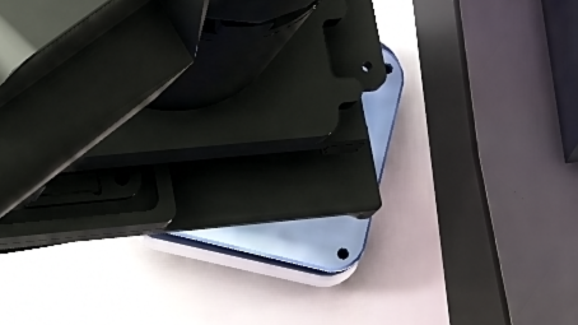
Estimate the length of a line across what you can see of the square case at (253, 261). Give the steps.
Real size ≈ 6.0 cm
Edge pixels: (147, 247), (351, 274)
Apparent size = √((351 − 147)² + (274 − 247)²) = 206 px
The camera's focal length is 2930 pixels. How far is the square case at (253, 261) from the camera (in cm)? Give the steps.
Depth = focal length × real size / apparent size = 2930 × 6.0 / 206 = 85.3 cm
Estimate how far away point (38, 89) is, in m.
0.521
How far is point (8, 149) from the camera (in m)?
0.521
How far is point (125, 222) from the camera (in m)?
0.646
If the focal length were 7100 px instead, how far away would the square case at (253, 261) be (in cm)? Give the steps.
Depth = focal length × real size / apparent size = 7100 × 6.0 / 206 = 206.8 cm
